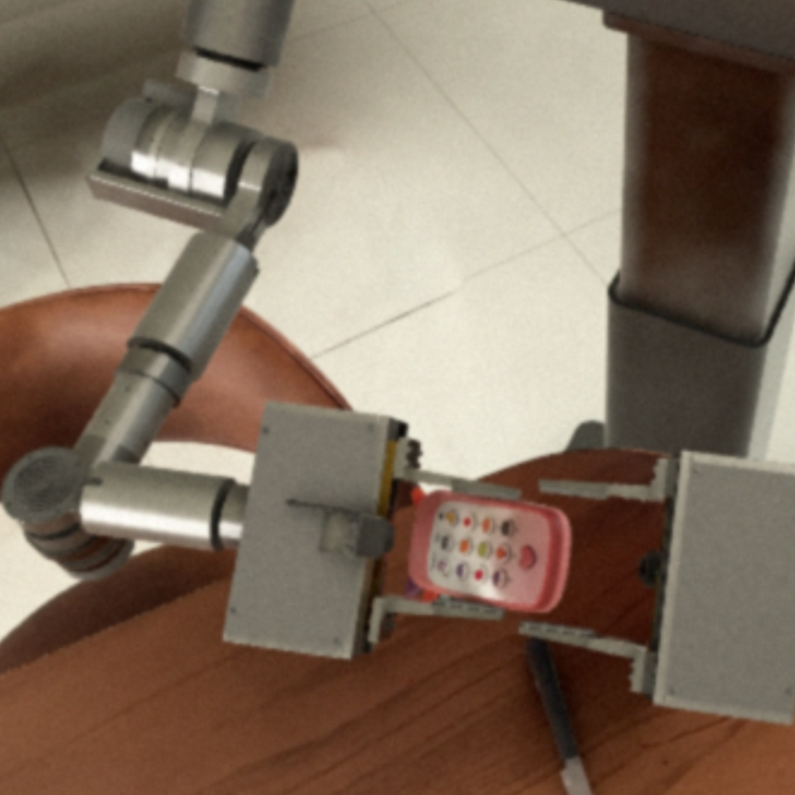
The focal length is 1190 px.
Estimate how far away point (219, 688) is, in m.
0.879
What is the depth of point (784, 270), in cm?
109.8
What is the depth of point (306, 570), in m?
0.741
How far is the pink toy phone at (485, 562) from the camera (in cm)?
74.1
